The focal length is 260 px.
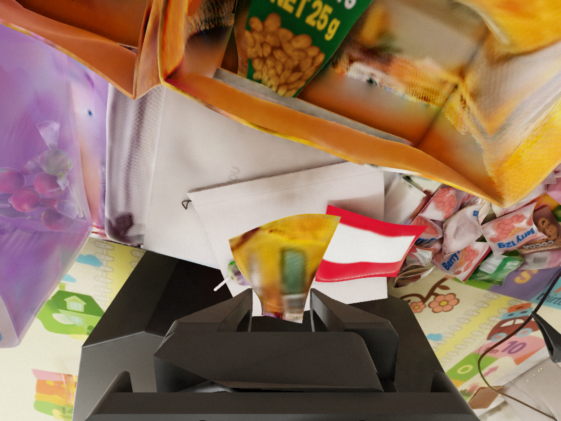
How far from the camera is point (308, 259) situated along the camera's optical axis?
0.476 ft

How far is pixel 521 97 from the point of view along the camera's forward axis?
15.6cm

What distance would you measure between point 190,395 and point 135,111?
0.610 feet

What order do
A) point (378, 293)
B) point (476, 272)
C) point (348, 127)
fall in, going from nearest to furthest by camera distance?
point (348, 127) → point (378, 293) → point (476, 272)

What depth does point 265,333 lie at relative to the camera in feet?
0.29

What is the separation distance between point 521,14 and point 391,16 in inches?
2.81

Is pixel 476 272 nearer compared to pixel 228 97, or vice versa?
pixel 228 97

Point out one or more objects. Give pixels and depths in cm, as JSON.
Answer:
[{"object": "yellow snack packet", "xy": [288, 257], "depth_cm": 14.7}]

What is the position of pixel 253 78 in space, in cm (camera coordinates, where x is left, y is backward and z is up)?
(2.0, -19.3, 9.9)

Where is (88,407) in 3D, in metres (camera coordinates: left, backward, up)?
(0.280, -0.375, -0.288)

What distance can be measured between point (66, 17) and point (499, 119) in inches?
11.70

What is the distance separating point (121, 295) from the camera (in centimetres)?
36.1

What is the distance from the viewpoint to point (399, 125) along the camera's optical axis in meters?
0.21

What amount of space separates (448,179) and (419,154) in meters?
0.03

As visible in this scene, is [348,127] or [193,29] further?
[348,127]

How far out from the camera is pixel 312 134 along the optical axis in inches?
5.78

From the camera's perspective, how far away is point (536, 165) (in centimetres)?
12.9

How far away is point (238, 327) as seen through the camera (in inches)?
5.88
